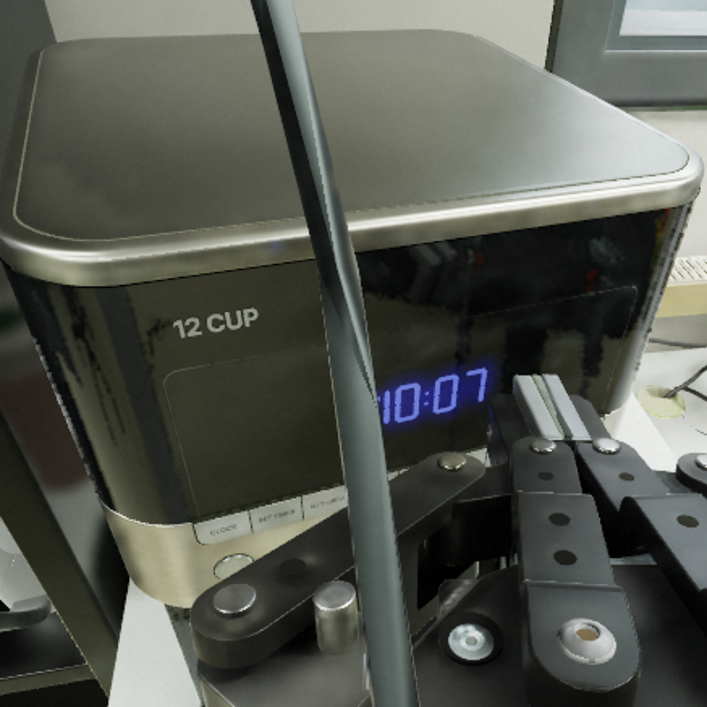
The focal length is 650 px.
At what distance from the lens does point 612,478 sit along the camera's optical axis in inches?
4.46

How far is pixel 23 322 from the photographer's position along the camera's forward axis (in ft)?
1.362

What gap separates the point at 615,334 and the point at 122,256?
0.149 metres

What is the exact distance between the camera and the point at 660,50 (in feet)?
2.285

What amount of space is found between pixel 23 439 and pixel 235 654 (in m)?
0.354

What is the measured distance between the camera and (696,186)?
0.608 ft

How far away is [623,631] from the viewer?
0.222ft

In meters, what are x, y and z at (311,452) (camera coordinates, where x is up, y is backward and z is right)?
(-0.030, -0.197, -0.012)

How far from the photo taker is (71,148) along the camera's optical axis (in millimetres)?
194

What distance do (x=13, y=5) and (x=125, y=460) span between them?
1.344ft

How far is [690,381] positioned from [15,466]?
0.793 m

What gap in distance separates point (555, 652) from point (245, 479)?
0.460 ft

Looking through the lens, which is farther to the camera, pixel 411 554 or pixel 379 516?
pixel 411 554

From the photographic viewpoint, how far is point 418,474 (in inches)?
4.68

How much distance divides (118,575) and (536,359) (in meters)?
0.444

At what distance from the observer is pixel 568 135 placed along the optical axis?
20.7 centimetres

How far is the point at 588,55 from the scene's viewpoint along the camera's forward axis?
2.268 ft

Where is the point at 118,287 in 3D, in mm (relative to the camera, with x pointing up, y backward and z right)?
(14, -150, -50)

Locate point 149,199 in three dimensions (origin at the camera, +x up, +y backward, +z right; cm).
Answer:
(3.6, -16.6, -4.8)
